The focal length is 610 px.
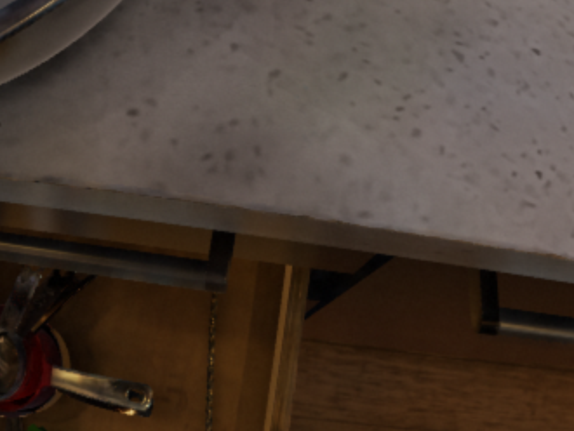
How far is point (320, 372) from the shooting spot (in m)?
1.063

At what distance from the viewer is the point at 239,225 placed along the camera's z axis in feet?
0.667

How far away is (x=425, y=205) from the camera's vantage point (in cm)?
18.7

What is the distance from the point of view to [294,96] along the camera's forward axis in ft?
0.630

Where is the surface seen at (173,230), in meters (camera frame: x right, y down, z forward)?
(-0.059, 0.008, 0.317)

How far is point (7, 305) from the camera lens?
1.351ft

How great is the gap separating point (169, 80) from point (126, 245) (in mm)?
316

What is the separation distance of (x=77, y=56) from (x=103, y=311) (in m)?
0.319

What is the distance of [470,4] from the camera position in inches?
8.12

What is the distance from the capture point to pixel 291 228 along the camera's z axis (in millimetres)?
198

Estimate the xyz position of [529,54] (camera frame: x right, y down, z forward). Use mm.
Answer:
(87, -58, 203)

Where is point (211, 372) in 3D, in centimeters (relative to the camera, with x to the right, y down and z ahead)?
(-5.8, 12.2, 46.2)

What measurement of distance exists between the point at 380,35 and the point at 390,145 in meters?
0.040

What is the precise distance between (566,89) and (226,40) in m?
0.119

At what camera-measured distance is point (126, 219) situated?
0.306 meters

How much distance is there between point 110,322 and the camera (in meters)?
0.469
